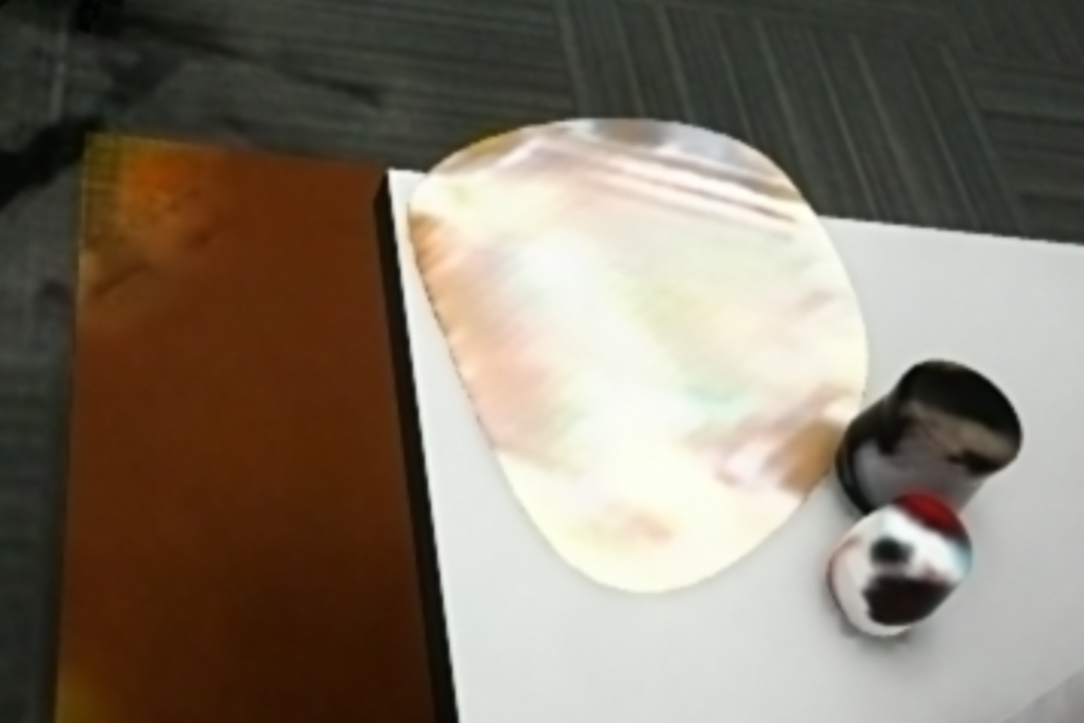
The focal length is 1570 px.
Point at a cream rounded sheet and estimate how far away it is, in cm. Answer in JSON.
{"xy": [645, 426], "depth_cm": 79.8}
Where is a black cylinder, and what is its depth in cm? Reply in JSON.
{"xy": [927, 442], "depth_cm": 75.6}
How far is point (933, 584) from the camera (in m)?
0.722
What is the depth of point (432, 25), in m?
1.946
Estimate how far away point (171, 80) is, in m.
1.775
